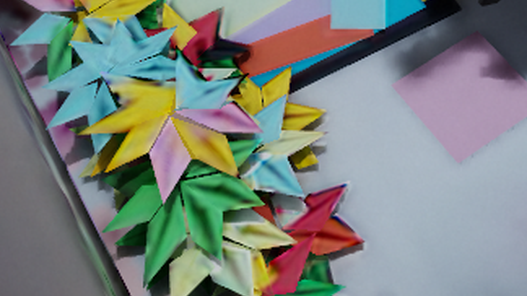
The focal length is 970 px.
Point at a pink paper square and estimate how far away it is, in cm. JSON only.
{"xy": [454, 101], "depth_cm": 62.5}
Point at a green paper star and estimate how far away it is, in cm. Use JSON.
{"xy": [169, 220], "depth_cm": 54.5}
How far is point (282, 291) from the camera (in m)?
0.54
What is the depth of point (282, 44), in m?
0.65
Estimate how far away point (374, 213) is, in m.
0.59
